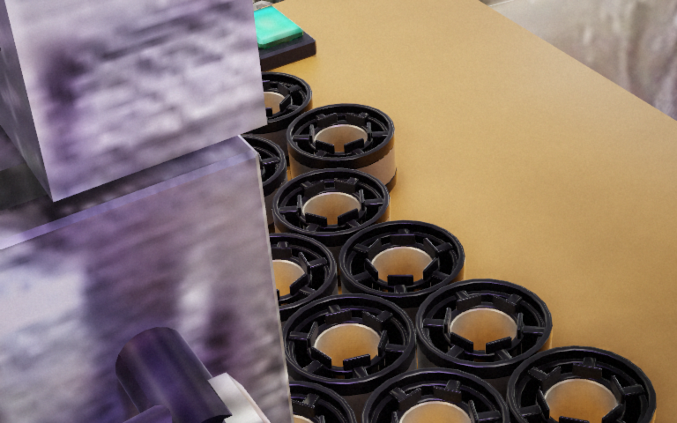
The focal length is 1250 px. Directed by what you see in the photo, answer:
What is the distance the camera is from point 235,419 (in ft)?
0.390

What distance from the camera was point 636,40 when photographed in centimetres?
48.6

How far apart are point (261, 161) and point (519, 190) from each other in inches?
2.42

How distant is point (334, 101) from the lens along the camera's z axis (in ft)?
1.101

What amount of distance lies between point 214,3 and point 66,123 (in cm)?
1.7

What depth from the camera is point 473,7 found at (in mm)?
375

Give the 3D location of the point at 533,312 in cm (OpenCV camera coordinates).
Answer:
(3.7, 1.9, 24.0)

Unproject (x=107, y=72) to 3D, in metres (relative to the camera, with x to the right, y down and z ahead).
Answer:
(-0.020, -0.012, 0.110)

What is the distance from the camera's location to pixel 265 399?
0.470 ft

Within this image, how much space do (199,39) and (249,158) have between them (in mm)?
17

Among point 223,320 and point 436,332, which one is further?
point 436,332

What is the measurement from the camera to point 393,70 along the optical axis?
13.67 inches

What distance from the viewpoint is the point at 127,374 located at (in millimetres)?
127

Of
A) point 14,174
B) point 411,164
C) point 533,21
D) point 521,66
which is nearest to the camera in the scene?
point 14,174

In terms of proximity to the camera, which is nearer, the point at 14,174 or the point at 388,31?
the point at 14,174

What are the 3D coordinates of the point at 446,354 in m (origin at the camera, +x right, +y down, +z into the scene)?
(0.020, 0.026, 0.229)

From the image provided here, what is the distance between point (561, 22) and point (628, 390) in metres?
0.273

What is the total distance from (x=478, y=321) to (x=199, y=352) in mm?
118

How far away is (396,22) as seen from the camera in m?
0.371

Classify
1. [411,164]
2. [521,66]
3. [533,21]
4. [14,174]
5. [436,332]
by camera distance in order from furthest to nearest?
[533,21]
[521,66]
[411,164]
[436,332]
[14,174]

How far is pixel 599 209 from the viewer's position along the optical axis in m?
0.287

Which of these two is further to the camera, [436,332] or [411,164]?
[411,164]

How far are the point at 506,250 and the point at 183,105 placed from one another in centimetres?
17.1
